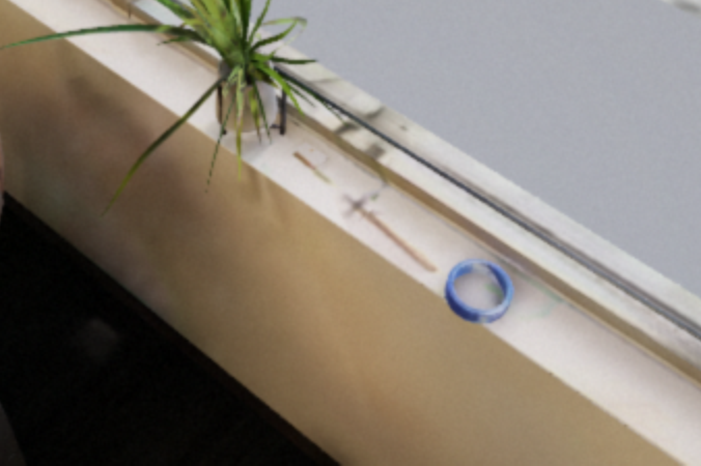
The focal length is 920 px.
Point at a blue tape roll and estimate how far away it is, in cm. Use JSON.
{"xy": [492, 317], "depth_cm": 129.3}
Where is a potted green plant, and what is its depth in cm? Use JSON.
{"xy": [249, 112], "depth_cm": 142.7}
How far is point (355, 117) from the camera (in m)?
1.493
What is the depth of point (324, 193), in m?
1.437
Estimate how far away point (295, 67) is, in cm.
156.6
